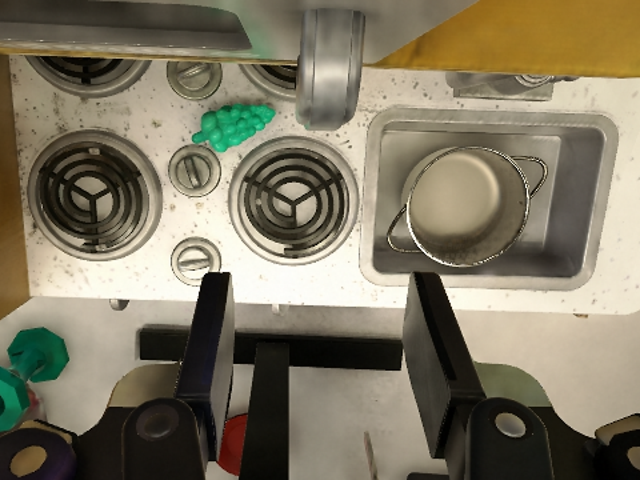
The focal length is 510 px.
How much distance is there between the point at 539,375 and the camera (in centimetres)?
123.0

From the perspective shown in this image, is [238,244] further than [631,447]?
Yes

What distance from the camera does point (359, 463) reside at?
4.137 feet

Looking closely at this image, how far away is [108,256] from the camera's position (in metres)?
0.51

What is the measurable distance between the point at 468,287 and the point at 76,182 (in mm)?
423

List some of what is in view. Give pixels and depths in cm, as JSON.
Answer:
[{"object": "hob knob", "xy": [198, 262], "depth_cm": 51.2}, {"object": "silver metal pot", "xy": [462, 218], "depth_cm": 60.4}, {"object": "green toy", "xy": [250, 120], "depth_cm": 48.0}]

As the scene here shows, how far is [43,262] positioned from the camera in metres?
0.52

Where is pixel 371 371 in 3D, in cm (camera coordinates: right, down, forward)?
(12.0, 31.0, 120.3)

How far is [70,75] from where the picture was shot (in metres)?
0.46

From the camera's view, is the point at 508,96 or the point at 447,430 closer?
the point at 447,430

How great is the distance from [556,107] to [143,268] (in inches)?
17.84

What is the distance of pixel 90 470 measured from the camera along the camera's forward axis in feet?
0.26

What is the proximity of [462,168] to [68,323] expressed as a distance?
955 mm

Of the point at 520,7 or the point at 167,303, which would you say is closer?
the point at 520,7

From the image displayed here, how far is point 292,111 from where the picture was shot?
0.50 m

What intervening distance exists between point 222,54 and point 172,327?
99.8 cm

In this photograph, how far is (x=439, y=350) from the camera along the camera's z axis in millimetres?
99

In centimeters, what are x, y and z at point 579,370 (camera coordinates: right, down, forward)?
(61.2, 30.8, 123.3)
